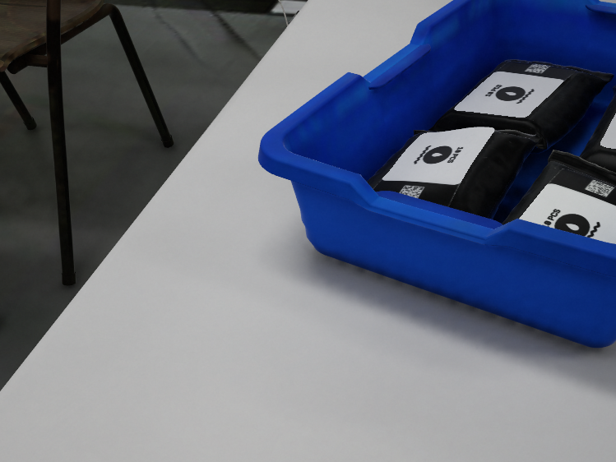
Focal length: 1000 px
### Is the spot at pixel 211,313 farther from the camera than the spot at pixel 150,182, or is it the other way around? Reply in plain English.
In this photo, of the spot at pixel 211,313 and the spot at pixel 150,182, the more distant one is the spot at pixel 150,182.

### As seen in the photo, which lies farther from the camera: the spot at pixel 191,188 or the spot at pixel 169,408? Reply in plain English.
Comparing how far the spot at pixel 191,188 and the spot at pixel 169,408 are from the camera, the farther is the spot at pixel 191,188.

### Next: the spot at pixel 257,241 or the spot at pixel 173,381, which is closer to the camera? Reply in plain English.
In the depth comparison of the spot at pixel 257,241 and the spot at pixel 173,381, the closer one is the spot at pixel 173,381.

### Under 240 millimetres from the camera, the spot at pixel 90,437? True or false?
False.

